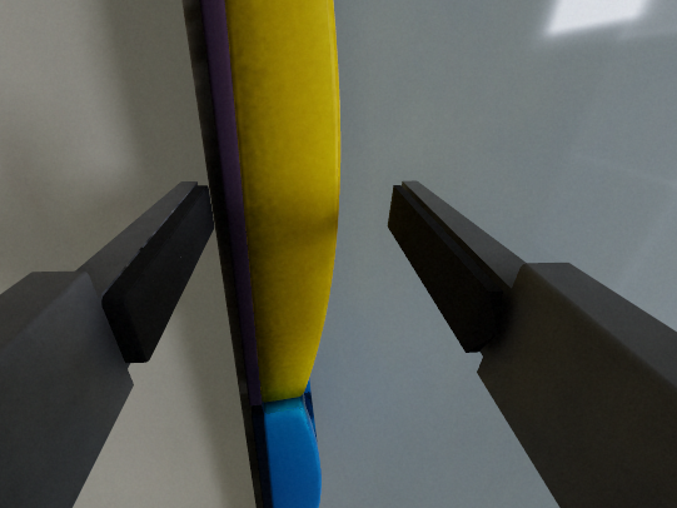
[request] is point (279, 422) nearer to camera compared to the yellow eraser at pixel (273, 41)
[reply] No
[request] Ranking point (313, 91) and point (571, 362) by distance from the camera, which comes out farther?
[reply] Point (313, 91)
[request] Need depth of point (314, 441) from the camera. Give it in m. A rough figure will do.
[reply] About 0.14 m
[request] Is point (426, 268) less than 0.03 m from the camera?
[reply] No
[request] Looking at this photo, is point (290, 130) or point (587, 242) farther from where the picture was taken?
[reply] Point (587, 242)
